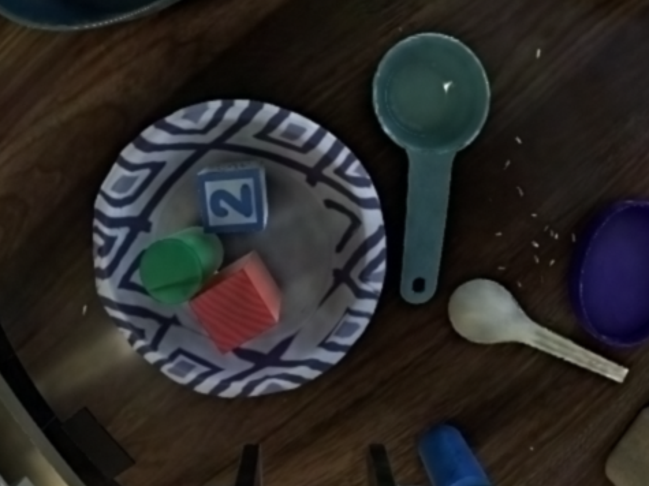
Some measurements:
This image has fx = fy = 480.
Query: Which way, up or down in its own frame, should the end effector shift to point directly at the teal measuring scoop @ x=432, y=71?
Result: up
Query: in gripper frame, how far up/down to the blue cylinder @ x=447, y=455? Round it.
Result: down by 5 centimetres
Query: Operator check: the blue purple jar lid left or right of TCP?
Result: right
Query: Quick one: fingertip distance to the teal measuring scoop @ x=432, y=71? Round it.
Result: approximately 21 centimetres
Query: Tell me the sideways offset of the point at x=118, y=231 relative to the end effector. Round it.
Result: left by 10 centimetres
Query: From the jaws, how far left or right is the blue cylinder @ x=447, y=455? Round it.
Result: right by 8 centimetres
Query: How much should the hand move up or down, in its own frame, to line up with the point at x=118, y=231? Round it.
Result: up by 8 centimetres
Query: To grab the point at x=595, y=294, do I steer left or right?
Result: right
